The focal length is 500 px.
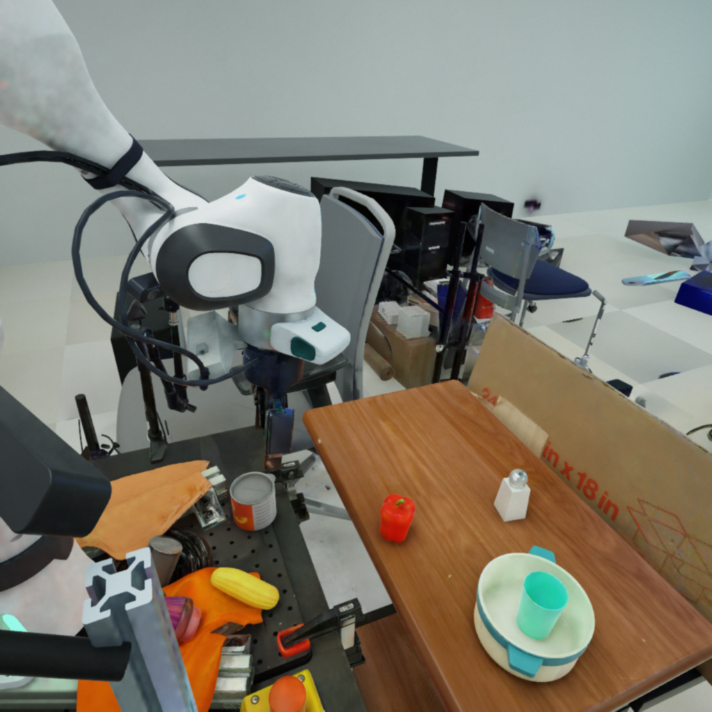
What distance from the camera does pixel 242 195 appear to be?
19.10 inches

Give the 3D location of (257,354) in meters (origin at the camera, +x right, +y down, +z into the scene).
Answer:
(-0.113, -0.001, 0.570)

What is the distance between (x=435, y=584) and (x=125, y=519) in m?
0.431

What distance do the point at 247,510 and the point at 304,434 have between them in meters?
0.546

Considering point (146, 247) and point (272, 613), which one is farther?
point (272, 613)

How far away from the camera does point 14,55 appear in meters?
0.333

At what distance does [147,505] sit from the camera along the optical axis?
711 millimetres

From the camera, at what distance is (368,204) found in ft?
4.065

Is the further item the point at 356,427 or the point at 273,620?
the point at 356,427

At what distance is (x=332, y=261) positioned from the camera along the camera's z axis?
52.94 inches

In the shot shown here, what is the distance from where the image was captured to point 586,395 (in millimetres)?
791

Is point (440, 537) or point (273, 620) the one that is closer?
point (273, 620)

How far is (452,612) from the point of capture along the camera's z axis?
60.2 cm

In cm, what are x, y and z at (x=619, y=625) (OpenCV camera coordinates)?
(31.7, 32.4, 59.6)

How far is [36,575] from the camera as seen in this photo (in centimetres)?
51.0

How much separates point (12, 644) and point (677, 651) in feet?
2.194

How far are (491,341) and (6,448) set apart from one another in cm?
86.7
